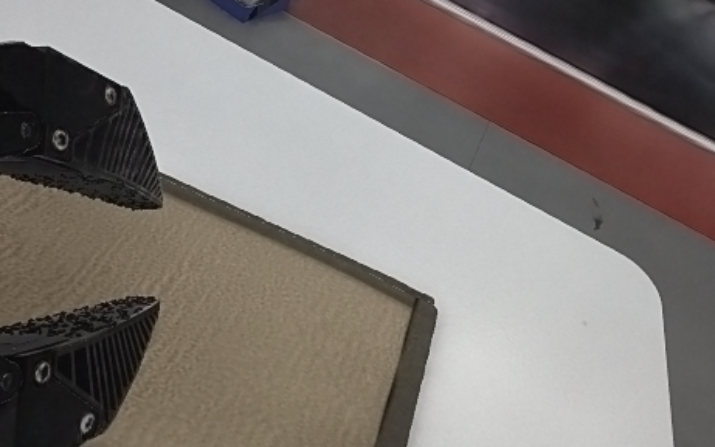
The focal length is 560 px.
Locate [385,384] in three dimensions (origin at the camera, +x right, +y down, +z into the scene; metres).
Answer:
(0.016, 0.091, 0.325)

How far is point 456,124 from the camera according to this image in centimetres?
206.4

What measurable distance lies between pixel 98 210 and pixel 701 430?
1.638 meters

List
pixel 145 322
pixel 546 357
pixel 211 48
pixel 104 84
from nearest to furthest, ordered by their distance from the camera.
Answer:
pixel 104 84 → pixel 145 322 → pixel 546 357 → pixel 211 48

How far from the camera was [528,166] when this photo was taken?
2036 mm

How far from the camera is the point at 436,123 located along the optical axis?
6.641 ft

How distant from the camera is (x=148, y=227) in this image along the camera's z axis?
0.340m

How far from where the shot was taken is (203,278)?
0.331 m

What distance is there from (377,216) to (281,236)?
8.3cm

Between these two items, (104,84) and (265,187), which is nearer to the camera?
(104,84)

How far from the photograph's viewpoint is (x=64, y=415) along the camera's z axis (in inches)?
5.34

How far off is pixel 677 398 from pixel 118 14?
5.332 feet

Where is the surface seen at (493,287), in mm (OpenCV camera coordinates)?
(101, 47, 412)

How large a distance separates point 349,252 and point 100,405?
0.246 m

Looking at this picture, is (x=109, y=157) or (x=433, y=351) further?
(x=433, y=351)

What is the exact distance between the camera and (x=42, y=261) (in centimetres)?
30.5

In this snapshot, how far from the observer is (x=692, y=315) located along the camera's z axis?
5.819 ft

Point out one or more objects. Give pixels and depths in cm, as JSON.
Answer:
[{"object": "blue bin", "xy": [244, 13], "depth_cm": 199.9}]
